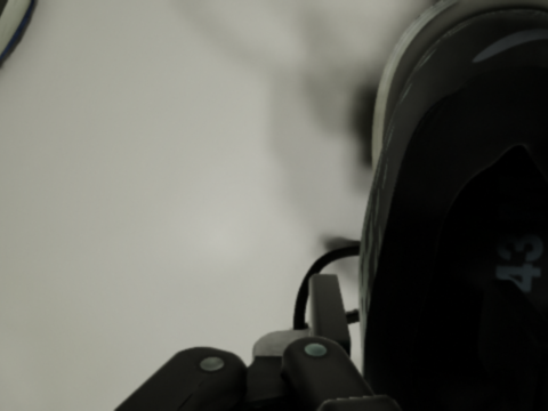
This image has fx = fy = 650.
The range from the camera to pixel (x=103, y=407) is 0.314 metres.
distance from pixel (x=125, y=375) to pixel (x=501, y=246) is roughly 0.185 metres
From the viewpoint of this photo, pixel (x=117, y=346) is 0.302 metres away.
